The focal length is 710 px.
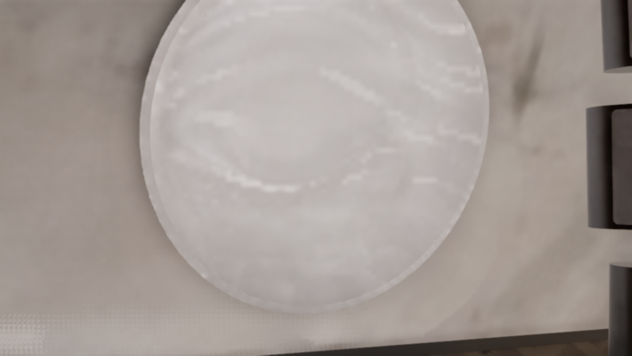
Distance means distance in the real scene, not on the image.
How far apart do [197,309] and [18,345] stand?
0.061m

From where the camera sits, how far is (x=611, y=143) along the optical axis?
0.161 metres

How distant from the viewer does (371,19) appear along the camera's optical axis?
0.771 ft

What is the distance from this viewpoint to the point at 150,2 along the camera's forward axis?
209 millimetres

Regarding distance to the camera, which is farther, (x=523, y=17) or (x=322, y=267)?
(x=523, y=17)

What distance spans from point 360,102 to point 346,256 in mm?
54

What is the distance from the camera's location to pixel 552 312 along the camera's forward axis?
0.355 meters

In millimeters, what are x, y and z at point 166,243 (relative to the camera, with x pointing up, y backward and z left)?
(-22, -241, 51)

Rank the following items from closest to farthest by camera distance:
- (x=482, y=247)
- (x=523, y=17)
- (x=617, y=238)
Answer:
(x=523, y=17), (x=482, y=247), (x=617, y=238)

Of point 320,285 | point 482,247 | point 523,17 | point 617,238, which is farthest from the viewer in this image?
point 617,238

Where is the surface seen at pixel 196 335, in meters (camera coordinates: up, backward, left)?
(-0.058, -0.261, 0.044)

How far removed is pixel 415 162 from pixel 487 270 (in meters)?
0.096

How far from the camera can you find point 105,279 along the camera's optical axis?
23.6 centimetres

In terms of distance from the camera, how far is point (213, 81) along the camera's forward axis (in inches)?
8.75

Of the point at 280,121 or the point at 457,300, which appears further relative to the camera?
the point at 457,300

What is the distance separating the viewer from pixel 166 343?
256 mm

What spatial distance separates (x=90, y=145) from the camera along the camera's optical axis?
0.710ft

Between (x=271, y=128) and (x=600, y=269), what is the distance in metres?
0.212

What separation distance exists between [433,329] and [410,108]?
0.118m

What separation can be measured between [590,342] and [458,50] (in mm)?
224

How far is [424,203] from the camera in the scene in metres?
0.245

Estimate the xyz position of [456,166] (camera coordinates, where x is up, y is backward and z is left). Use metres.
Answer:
(0.004, -0.242, -0.048)
